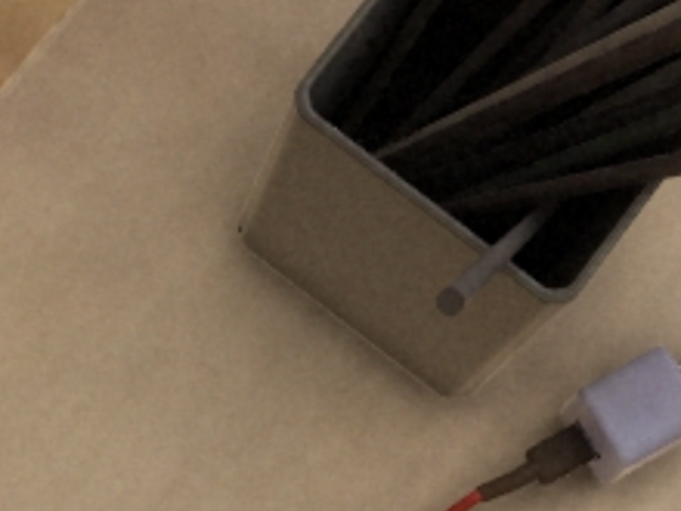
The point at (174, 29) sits 122.0 cm from the camera.
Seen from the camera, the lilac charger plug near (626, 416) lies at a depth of 118.3 cm.
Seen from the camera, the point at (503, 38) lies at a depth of 113.2 cm.
